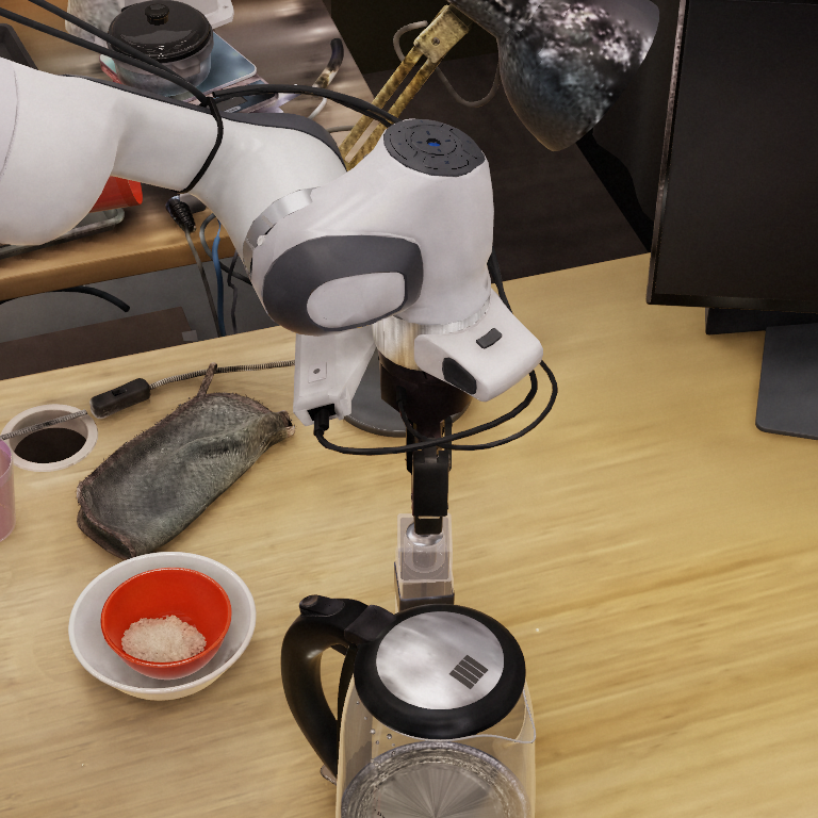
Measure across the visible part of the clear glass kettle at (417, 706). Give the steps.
Actual span ≈ 19.9 cm
Edges: (288, 706), (532, 706)
Span in pixels = 532 - 288 = 244 px
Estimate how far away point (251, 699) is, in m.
1.62
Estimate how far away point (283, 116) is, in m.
1.36
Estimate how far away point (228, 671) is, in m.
1.65
